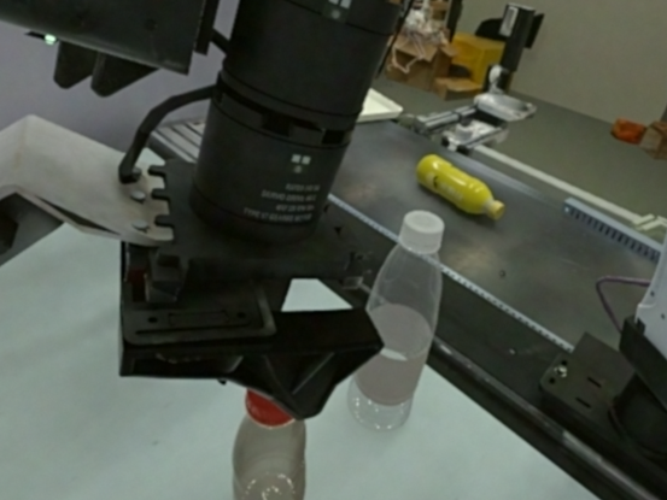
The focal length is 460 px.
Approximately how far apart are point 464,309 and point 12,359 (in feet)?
1.611

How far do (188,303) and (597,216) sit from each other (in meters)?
0.821

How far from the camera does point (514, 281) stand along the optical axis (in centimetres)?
66.8

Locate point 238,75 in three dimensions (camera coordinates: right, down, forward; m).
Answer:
(-0.033, -0.063, 0.164)

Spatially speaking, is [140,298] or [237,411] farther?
[237,411]

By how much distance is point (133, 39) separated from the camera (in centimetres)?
14.6

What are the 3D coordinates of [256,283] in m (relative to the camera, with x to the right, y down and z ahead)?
(-0.030, 0.012, 0.201)

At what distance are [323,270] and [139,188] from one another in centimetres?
8.3

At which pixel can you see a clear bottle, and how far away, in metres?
[407, 350], 0.394 metres

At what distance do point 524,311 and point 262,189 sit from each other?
0.537 meters

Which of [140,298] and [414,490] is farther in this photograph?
[414,490]

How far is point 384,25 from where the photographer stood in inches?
6.09

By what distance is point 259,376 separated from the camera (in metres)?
0.226

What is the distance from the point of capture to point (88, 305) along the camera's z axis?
0.574 metres

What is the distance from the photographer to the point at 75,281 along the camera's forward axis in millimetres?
602

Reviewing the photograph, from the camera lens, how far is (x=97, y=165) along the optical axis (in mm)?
197

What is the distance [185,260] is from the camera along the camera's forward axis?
174 mm

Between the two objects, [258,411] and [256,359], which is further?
[258,411]
